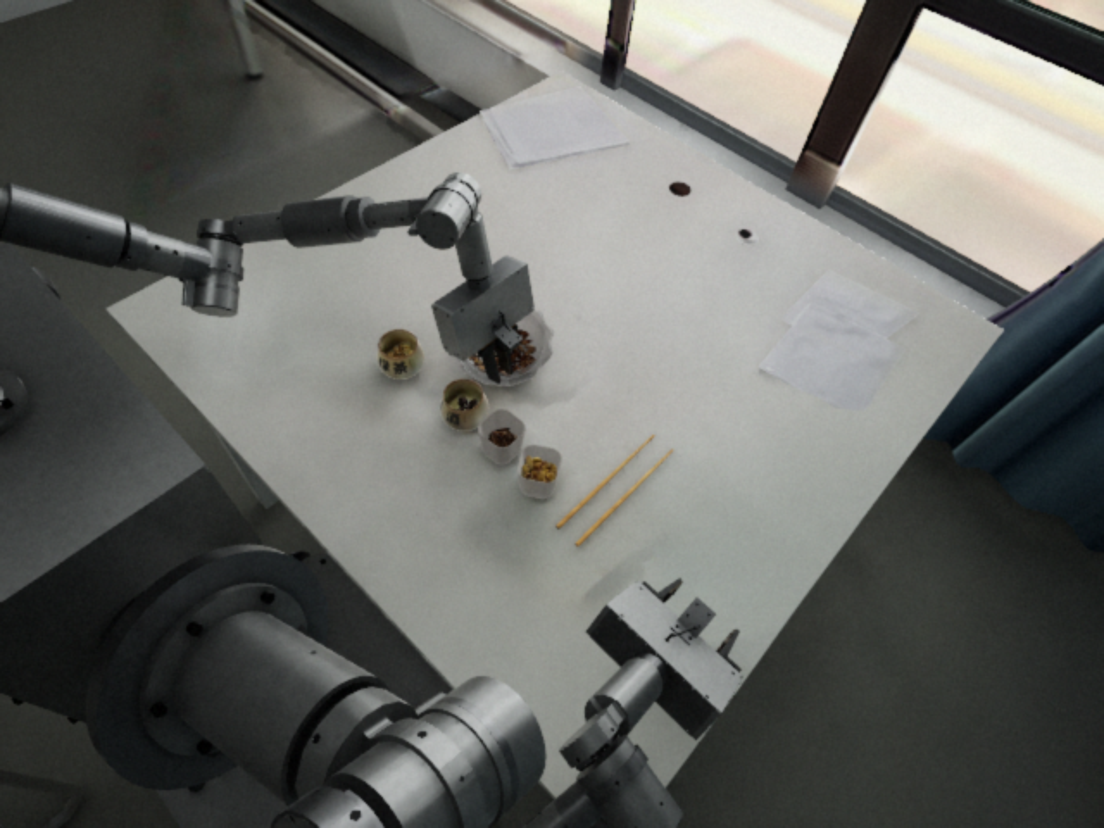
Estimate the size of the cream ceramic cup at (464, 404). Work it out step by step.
Actual size ≈ 8.7 cm
Edges: (464, 379), (464, 430)
Apparent size = 430 - 379 = 51 px
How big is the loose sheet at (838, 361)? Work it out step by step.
Actual size ≈ 19.5 cm
Edges: (785, 335), (883, 384)
Apparent size = √((883 - 785)² + (384 - 335)²) = 110 px
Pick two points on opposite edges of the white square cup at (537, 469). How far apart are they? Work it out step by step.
Actual size ≈ 8.0 cm
Edges: (531, 496), (544, 446)
Apparent size = √((544 - 531)² + (496 - 446)²) = 52 px
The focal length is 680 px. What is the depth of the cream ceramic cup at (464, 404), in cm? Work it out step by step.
Distance from the camera = focal length · actual size / apparent size = 680 · 8.7 / 51 = 116.0 cm
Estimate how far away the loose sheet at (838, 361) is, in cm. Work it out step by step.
Distance from the camera = focal length · actual size / apparent size = 680 · 19.5 / 110 = 120.5 cm
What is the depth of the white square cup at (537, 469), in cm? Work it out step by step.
Distance from the camera = focal length · actual size / apparent size = 680 · 8.0 / 52 = 104.6 cm
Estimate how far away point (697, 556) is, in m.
1.030
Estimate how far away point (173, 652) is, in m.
0.431
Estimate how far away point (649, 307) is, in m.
1.309
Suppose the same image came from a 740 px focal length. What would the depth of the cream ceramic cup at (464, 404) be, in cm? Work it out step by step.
Distance from the camera = focal length · actual size / apparent size = 740 · 8.7 / 51 = 126.2 cm
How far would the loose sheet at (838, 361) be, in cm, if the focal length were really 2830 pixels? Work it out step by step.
Distance from the camera = focal length · actual size / apparent size = 2830 · 19.5 / 110 = 501.7 cm
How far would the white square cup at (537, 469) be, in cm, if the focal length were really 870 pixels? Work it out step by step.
Distance from the camera = focal length · actual size / apparent size = 870 · 8.0 / 52 = 133.8 cm
